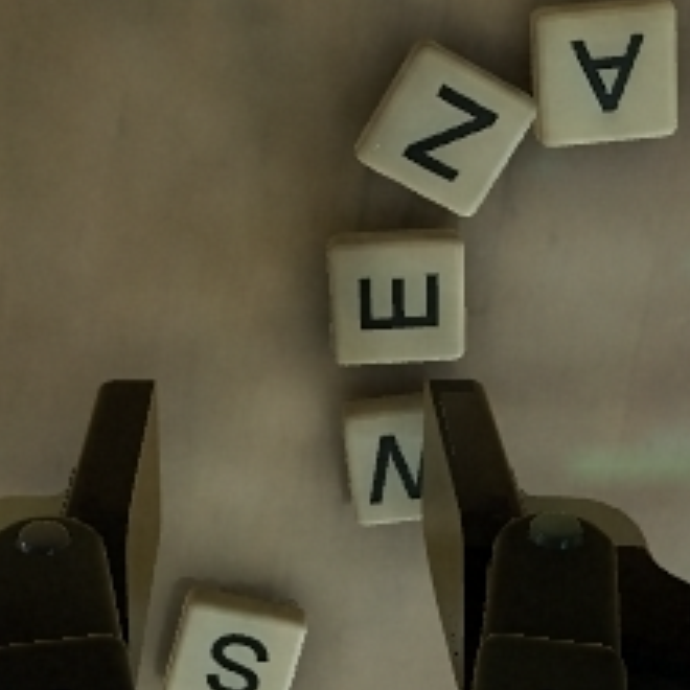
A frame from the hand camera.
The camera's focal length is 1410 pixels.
**Question:** Could you check if the spot at pixel 550,208 is closer to the camera than 4 inches? Write 1 for yes and 0 for no.
**Answer:** 0

**Question:** Could you check if the letter tile at 616,70 is closer to the camera than 3 inches? Write 1 for yes and 0 for no.
**Answer:** 0

**Question:** Could you check if the spot at pixel 255,136 is closer to the camera than 4.5 inches? Write 1 for yes and 0 for no.
**Answer:** 0

